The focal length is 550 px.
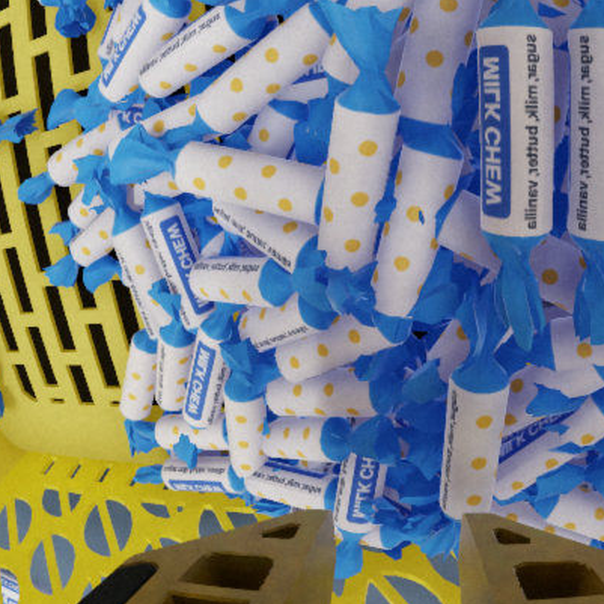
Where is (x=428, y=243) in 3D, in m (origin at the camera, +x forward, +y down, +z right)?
(0.104, -0.012, 0.024)

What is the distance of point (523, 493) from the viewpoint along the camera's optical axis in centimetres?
11.9

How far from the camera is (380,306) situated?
0.111 meters

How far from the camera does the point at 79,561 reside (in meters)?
0.173

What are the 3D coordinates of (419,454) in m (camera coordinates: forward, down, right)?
(0.127, 0.037, 0.028)

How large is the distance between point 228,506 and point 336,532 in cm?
5.6

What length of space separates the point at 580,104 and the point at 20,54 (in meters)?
0.178

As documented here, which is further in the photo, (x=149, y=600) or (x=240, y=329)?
(x=240, y=329)

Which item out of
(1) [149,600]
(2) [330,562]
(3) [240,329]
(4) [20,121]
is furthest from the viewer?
(4) [20,121]

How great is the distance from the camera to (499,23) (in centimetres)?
7.2

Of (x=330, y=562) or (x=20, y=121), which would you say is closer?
(x=330, y=562)

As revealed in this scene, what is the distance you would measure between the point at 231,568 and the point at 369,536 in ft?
0.248

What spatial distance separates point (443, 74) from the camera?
90 mm

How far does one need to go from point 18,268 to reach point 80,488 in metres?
0.092

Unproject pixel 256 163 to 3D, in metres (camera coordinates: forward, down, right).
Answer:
(0.114, -0.029, -0.010)

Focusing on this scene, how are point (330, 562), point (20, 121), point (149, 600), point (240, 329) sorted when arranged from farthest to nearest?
point (20, 121) → point (240, 329) → point (330, 562) → point (149, 600)

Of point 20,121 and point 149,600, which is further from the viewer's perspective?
point 20,121

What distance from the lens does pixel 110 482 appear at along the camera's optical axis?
0.209 m

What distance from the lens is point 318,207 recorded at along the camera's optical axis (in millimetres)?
110

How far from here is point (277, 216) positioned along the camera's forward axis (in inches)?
4.79

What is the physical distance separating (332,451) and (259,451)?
36mm

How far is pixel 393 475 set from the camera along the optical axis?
0.136m
